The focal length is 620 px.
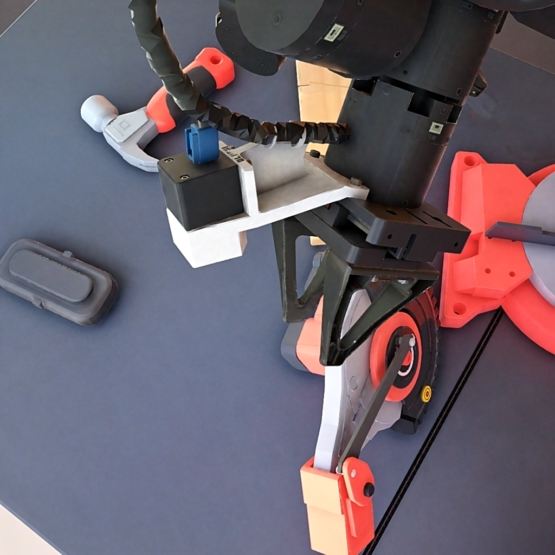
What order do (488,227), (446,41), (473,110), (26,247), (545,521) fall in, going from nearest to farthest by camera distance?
1. (446,41)
2. (545,521)
3. (488,227)
4. (26,247)
5. (473,110)

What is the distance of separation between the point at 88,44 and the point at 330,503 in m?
0.545

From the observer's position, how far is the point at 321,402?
0.512 metres

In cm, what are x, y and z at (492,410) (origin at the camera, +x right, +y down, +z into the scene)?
(17.3, 10.7, 49.9)

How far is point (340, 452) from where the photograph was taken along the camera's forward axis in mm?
405

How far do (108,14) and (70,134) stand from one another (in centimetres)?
16.1

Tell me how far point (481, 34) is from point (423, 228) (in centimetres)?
9.1

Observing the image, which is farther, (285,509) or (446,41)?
(285,509)

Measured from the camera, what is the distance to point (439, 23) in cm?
27.3

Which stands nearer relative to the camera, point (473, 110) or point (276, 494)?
point (276, 494)

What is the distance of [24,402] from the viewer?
53.0 cm

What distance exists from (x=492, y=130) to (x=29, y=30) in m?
0.511

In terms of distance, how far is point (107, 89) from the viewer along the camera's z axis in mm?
653

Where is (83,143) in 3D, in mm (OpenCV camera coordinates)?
(-196, -136, 629)

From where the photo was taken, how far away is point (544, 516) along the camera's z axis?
0.467 m

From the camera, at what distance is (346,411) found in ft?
1.346

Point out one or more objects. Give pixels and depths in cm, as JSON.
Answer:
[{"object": "dark grey stepped bar", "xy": [526, 236], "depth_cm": 49.6}, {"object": "dark grey case", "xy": [79, 291], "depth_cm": 53.8}]

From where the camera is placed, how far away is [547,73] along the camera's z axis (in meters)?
0.620
